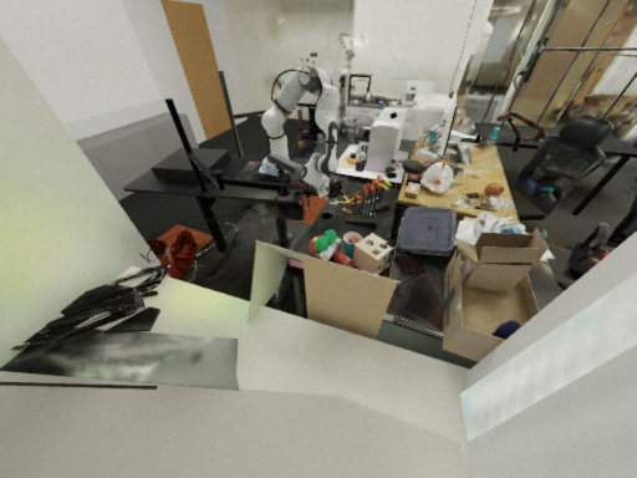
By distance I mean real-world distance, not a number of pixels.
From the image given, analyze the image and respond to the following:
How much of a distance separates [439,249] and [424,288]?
20.9cm

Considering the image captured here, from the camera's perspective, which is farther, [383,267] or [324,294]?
[383,267]

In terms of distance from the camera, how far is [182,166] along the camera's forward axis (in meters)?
1.547

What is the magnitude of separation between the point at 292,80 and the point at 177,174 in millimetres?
978

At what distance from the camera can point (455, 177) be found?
186.8 cm

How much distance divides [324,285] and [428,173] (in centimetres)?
127.7

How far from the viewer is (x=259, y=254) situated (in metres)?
0.890

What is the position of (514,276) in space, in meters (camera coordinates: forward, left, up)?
(0.791, -0.679, -0.132)

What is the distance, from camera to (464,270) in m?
0.901

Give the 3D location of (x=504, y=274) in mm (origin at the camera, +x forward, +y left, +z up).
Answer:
(794, -648, -123)

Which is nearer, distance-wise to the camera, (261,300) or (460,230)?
(261,300)

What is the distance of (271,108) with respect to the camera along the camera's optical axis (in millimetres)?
1306

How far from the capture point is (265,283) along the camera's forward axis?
40.37 inches

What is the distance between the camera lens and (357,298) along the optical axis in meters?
0.838

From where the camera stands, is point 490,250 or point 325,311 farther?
point 325,311

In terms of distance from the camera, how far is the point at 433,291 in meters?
1.002

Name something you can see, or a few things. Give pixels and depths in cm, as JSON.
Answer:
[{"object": "brown cardboard", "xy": [355, 300], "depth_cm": 85.4}, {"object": "white box", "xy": [388, 121], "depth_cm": 208.2}, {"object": "black tool stand", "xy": [368, 223], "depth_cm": 144.5}, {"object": "open cardboard box", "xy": [506, 250], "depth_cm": 73.0}, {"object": "dark plastic container", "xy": [422, 233], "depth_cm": 122.4}]

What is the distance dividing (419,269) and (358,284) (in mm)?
466
